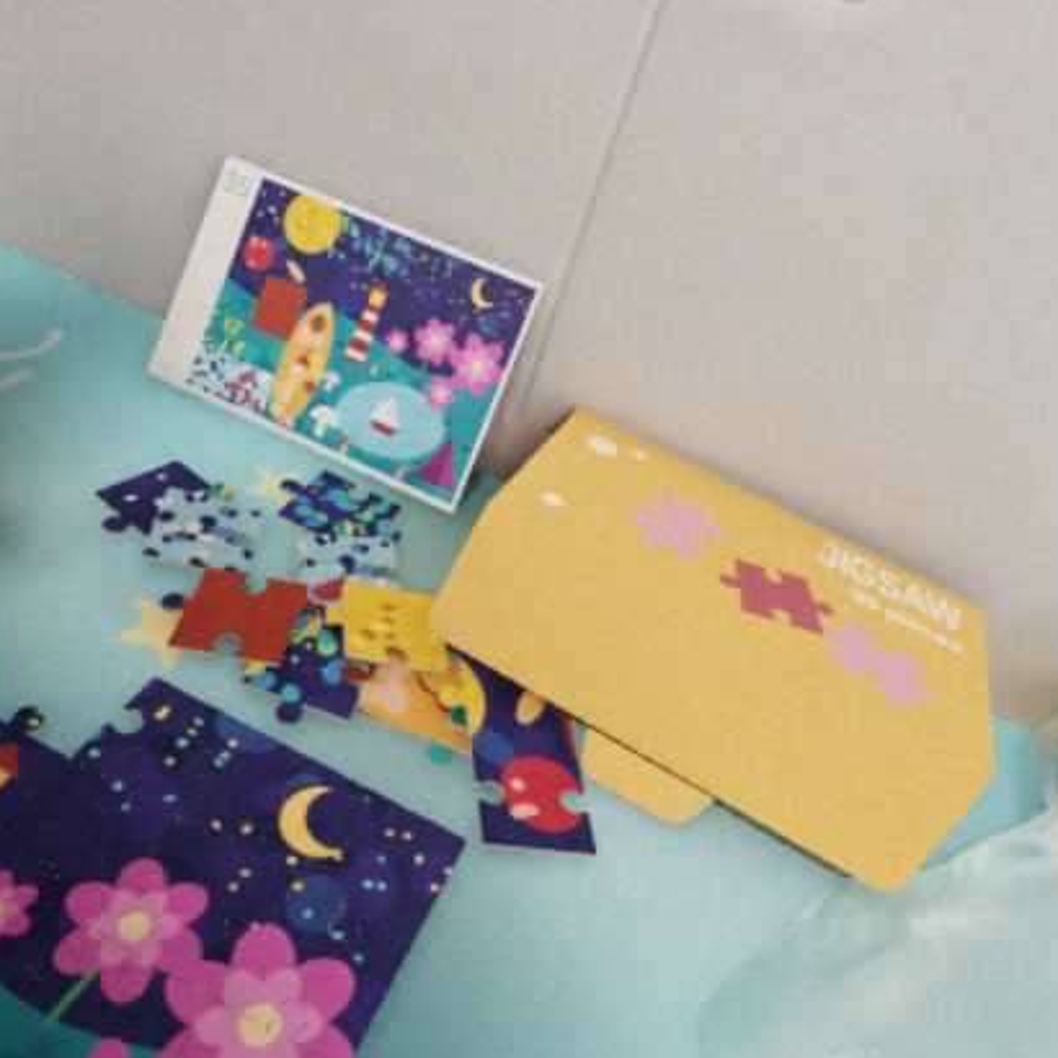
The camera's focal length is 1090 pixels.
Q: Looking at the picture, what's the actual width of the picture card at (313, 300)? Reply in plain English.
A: Best guess: 4.8 inches.
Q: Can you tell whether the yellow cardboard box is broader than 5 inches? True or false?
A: True
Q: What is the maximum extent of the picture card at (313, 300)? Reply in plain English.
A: Around 7.0 inches, longest side.
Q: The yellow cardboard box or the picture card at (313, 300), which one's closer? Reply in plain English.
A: Looks like the yellow cardboard box.
